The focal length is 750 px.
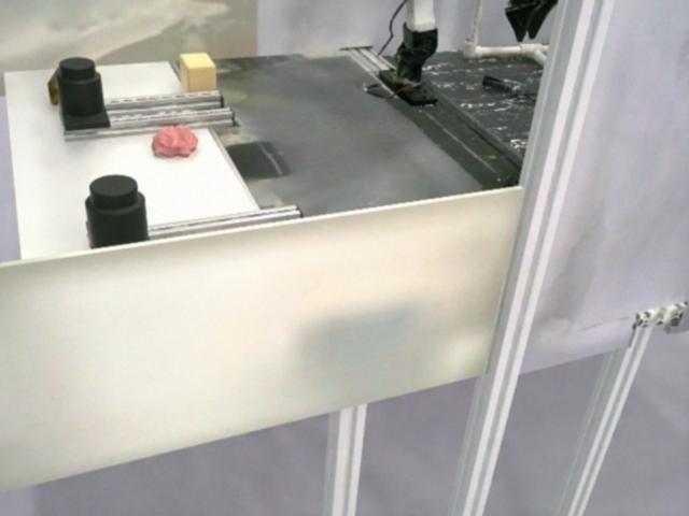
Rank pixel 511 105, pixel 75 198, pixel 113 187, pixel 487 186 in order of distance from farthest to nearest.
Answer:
pixel 511 105, pixel 487 186, pixel 75 198, pixel 113 187

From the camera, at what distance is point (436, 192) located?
140.1cm

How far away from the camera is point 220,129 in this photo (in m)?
1.574

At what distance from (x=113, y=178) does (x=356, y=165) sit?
0.539 metres

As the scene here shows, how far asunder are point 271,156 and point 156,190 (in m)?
0.254

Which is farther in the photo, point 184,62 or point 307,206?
point 184,62

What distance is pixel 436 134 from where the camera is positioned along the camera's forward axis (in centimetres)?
161.9

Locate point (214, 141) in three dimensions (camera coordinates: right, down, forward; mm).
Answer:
(-264, -238, 1524)

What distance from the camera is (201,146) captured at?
1500 millimetres

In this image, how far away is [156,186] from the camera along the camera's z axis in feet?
4.438

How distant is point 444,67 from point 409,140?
0.493 meters

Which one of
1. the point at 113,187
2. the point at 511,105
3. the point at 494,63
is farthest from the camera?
the point at 494,63

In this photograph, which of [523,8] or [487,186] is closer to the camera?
[487,186]

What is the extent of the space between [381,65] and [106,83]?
2.313 ft

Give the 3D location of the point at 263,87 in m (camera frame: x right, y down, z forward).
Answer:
(-0.194, -0.408, 1.787)

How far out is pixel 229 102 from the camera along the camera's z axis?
1.698m

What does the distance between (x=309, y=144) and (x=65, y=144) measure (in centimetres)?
48.2

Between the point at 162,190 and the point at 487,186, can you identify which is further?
the point at 487,186

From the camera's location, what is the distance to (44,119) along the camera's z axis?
61.20 inches

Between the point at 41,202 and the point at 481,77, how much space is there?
1158 mm

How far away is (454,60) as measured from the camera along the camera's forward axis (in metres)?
2.039

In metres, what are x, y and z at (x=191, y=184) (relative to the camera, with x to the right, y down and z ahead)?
(-0.281, -0.135, 1.368)

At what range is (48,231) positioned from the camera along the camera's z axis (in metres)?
1.206
